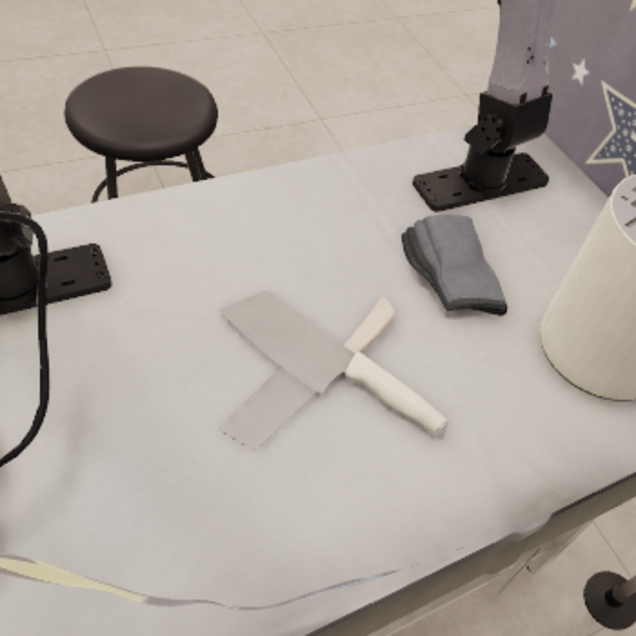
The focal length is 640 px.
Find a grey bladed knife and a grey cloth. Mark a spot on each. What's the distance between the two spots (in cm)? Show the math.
Grey bladed knife: pixel (286, 400), depth ~ 66.3 cm
Grey cloth: pixel (457, 284), depth ~ 76.2 cm
Difference in the image plane ~ 23.3 cm
Depth difference = 76.2 - 66.3 = 9.9 cm
Distance = sqrt(difference in the image plane**2 + depth difference**2) = sqrt(23.3**2 + 9.9**2) = 25.3 cm
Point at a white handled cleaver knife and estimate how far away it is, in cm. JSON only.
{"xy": [278, 329], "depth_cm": 70.8}
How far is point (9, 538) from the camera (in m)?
0.55
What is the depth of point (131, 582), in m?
0.54
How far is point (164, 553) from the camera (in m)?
0.56
